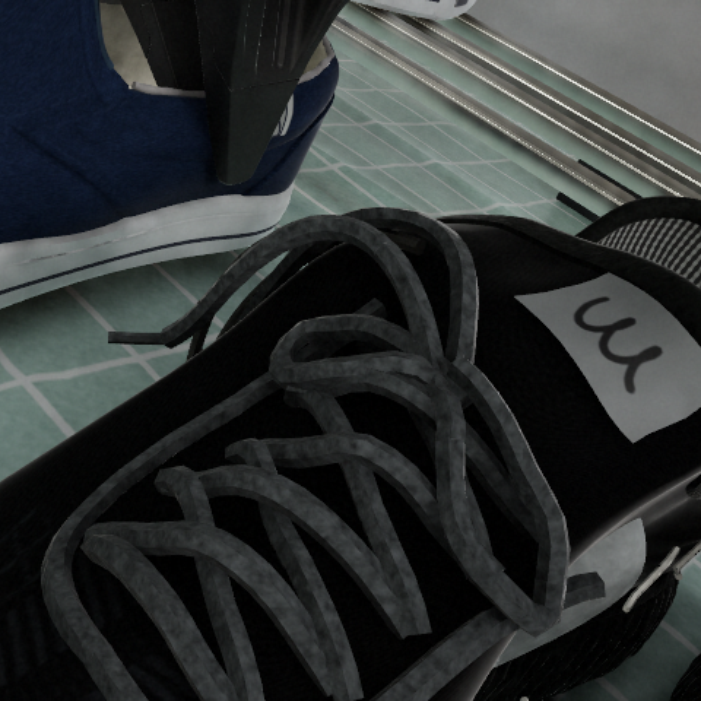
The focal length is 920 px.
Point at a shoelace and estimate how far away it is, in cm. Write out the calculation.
Position in the image: (454, 522)
Edges: (324, 385), (560, 620)
Size in the image = √((560 − 324)² + (620 − 385)²) = 333 px
Actual size ≈ 4.8 cm
Distance = focal length × actual size / size in the image = 920 × 4.8 / 333 = 13.3 cm
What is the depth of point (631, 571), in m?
0.160
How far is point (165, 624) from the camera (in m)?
0.115
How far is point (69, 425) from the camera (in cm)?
23.8
